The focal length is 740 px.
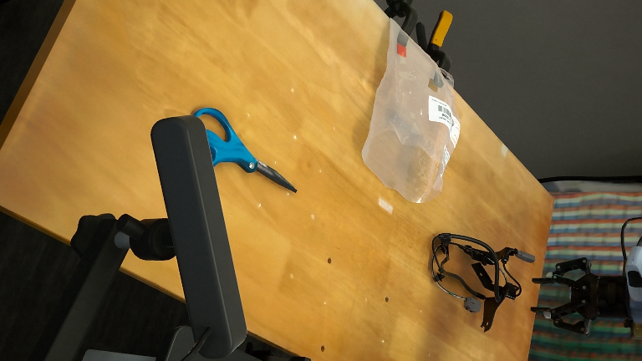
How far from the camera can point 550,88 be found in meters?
1.796

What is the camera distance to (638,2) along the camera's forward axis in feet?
4.867

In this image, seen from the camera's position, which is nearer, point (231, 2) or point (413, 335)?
point (231, 2)

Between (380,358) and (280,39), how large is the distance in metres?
0.541

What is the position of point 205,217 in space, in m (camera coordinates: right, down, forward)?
(-0.081, 0.026, 0.515)

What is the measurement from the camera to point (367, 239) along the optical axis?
1.213 meters

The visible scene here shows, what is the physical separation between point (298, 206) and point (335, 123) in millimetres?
160

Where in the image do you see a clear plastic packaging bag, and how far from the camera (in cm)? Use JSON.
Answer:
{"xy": [405, 129], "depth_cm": 118.6}

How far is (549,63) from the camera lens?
5.630ft

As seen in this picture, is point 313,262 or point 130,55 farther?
point 313,262

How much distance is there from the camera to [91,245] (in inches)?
23.12

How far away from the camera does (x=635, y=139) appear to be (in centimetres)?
187.0

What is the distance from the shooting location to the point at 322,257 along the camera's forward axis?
112.8 cm

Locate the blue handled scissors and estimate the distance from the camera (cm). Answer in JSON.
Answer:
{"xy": [235, 151], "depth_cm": 99.4}

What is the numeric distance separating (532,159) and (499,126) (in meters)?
0.170

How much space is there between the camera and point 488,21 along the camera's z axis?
165.4cm

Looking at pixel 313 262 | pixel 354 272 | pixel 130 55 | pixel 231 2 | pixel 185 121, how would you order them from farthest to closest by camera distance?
pixel 354 272
pixel 313 262
pixel 231 2
pixel 130 55
pixel 185 121

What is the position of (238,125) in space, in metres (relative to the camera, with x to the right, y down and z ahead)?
(-0.113, -0.075, 1.017)

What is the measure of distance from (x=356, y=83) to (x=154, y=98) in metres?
0.406
